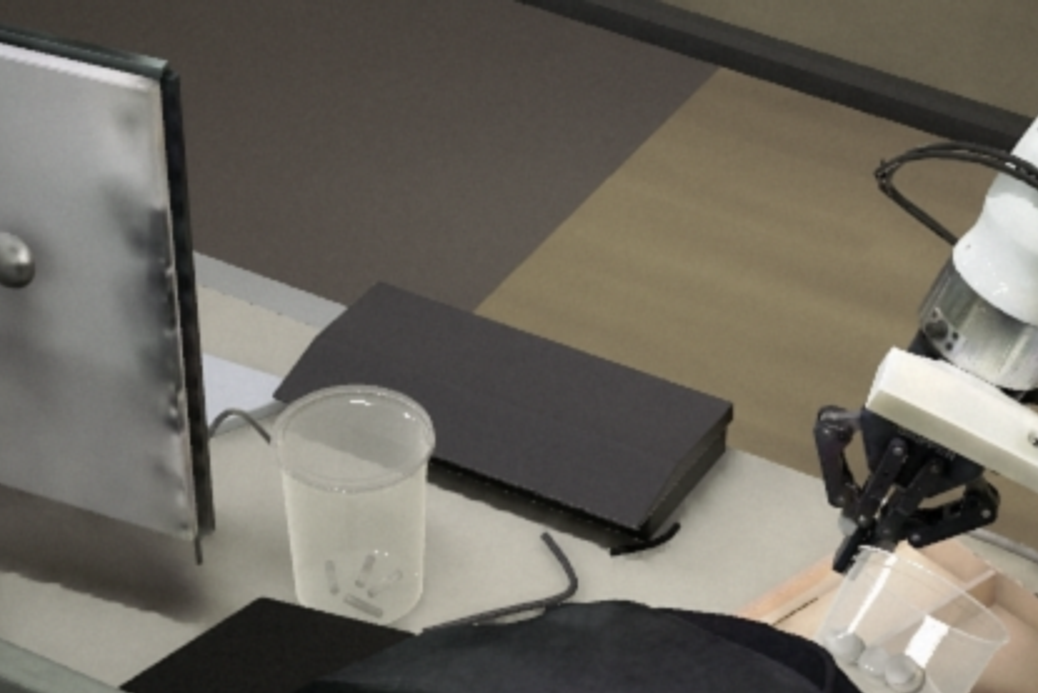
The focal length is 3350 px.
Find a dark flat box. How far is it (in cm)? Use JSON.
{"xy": [626, 466], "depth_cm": 236.9}
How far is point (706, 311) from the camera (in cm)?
383.2
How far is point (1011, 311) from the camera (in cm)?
197.7
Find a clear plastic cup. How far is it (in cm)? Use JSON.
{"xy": [931, 634], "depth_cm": 206.9}
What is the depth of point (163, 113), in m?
2.036
